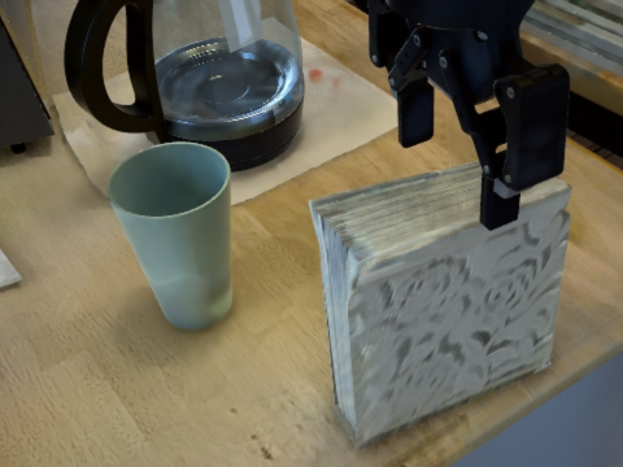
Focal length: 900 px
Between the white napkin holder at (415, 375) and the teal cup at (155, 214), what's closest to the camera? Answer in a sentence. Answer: Between the white napkin holder at (415, 375) and the teal cup at (155, 214), the one closer to the camera is the white napkin holder.
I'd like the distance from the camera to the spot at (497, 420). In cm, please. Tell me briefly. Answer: The depth at the spot at (497, 420) is 61.8cm.
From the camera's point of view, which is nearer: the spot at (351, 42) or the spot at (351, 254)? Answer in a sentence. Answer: Looking at the spot at (351, 42) and the spot at (351, 254), what sits nearer the lens is the spot at (351, 254).
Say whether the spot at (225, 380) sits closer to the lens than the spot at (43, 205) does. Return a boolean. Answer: true
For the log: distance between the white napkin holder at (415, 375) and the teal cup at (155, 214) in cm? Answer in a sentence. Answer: The white napkin holder at (415, 375) and the teal cup at (155, 214) sit about 24.0cm from each other.
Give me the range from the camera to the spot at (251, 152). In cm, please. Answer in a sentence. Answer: Along the camera's viewing axis, the spot at (251, 152) is 82.1cm out.
